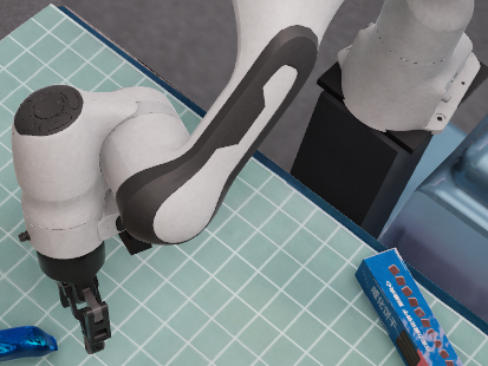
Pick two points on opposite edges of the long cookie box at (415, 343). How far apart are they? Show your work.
True span ≈ 6.4 cm
Opposite edges: (399, 353), (441, 328)
Span in pixels = √((441 − 399)² + (353 − 328)²) = 49 px
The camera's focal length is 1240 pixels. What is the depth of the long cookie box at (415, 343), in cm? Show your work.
Depth = focal length × true span / span in pixels = 1240 × 6.4 / 49 = 162.0 cm
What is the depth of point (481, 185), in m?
1.732
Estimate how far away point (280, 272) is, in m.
1.624
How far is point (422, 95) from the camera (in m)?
1.699
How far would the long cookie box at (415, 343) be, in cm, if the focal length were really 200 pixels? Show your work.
Depth = focal length × true span / span in pixels = 200 × 6.4 / 49 = 26.1 cm
